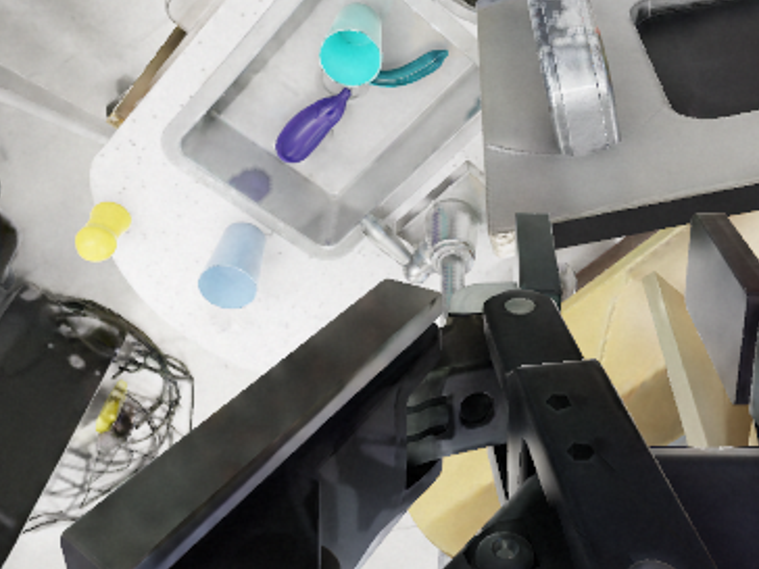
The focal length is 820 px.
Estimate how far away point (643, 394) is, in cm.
49.6
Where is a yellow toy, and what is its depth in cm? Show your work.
Pixel: (109, 221)
Edges: (85, 259), (119, 204)
Size in pixels = sqrt((119 - 85)^2 + (259 - 204)^2) = 65 px
Real size ≈ 5.5 cm
Distance from the camera = focal length * real size / size in pixels = 820 * 5.5 / 65 = 69.4 cm
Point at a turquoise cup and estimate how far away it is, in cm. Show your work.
Pixel: (345, 42)
Edges: (350, 4), (350, 87)
Size in pixels = 87 - 4 = 83 px
Real size ≈ 6.9 cm
Distance from the camera = focal length * real size / size in pixels = 820 * 6.9 / 83 = 68.2 cm
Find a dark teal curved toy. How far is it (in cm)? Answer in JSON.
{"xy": [393, 80], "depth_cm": 69.4}
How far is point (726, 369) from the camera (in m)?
0.144
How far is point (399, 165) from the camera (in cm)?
71.4
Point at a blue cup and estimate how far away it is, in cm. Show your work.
Pixel: (245, 261)
Edges: (218, 305), (257, 227)
Size in pixels = sqrt((257 - 218)^2 + (305 - 227)^2) = 87 px
Real size ≈ 7.4 cm
Distance from the camera = focal length * real size / size in pixels = 820 * 7.4 / 87 = 69.7 cm
